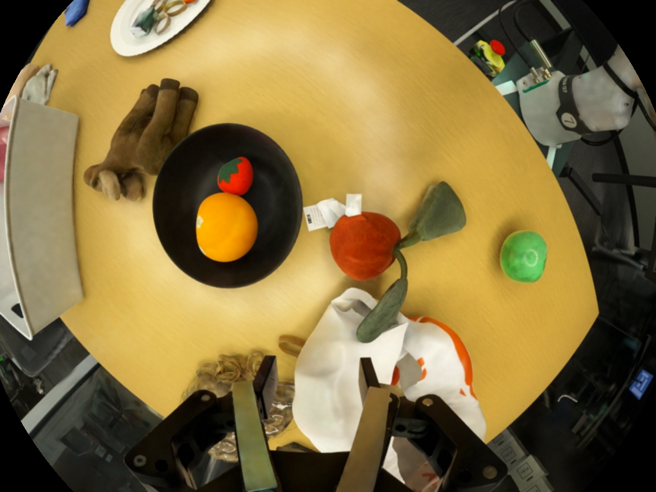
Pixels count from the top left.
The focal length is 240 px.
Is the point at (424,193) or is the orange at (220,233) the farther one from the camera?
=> the point at (424,193)
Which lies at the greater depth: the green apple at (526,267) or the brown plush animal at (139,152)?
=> the green apple
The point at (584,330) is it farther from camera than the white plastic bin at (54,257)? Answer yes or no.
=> yes
